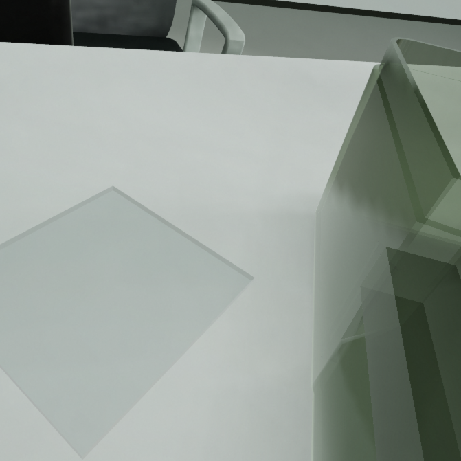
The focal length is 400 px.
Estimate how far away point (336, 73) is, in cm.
21.8
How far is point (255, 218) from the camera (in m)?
0.115
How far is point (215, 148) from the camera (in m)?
0.140
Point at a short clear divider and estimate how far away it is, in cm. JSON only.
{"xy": [108, 310], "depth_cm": 8.2}
